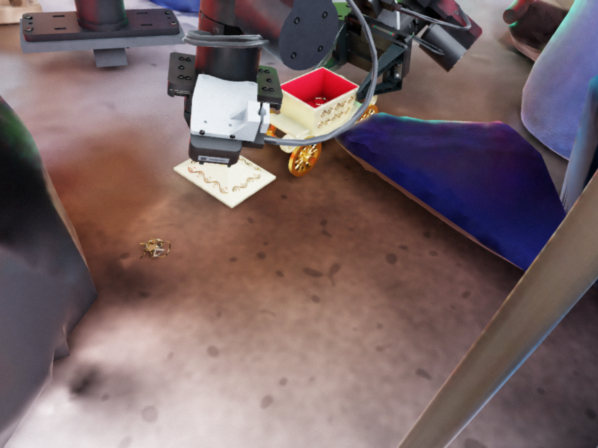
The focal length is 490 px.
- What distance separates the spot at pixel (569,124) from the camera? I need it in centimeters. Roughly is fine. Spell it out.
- sixty-three centimetres
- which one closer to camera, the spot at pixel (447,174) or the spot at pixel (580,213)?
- the spot at pixel (580,213)
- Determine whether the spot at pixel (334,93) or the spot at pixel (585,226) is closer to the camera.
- the spot at pixel (585,226)
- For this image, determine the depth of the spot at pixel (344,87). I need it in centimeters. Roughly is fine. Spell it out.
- sixty-four centimetres
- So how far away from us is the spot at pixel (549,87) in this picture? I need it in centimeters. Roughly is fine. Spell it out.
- sixty-four centimetres
